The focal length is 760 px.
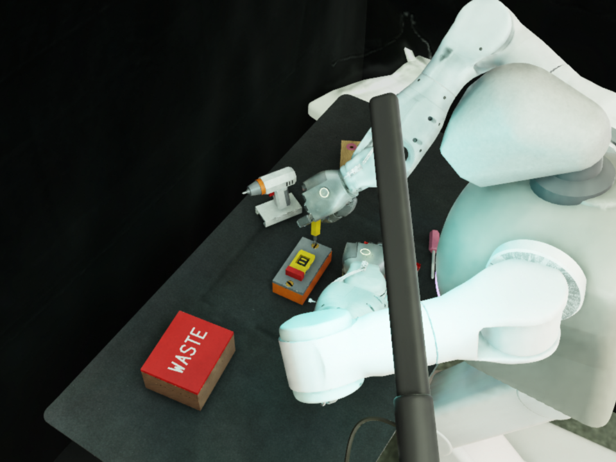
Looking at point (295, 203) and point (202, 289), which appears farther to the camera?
point (295, 203)

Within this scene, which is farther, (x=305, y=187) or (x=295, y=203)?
(x=295, y=203)

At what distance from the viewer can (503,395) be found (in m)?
1.49

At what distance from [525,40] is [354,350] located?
27.04 inches

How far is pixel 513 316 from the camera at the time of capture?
3.333 feet

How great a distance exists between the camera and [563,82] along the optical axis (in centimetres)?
109.0

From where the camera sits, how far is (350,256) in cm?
146.0

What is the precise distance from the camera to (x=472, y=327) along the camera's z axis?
3.374 feet

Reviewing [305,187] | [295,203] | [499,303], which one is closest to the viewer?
[499,303]

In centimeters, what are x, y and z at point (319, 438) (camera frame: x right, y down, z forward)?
(2.3, 39.6, 145.7)

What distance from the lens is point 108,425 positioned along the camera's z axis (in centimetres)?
146.4

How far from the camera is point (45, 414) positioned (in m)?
1.48

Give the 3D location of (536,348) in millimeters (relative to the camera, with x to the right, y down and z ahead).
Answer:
(317, 162, 1059)

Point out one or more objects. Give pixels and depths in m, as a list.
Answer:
- box (176, 395): 1.481 m
- drill (281, 196): 1.766 m
- flat lid (186, 345): 1.500 m
- cover (291, 271): 1.637 m

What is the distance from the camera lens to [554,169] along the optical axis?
1.10m

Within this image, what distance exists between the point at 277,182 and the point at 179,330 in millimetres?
411

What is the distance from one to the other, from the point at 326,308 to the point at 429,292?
55.2 cm

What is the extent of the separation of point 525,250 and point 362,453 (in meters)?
0.58
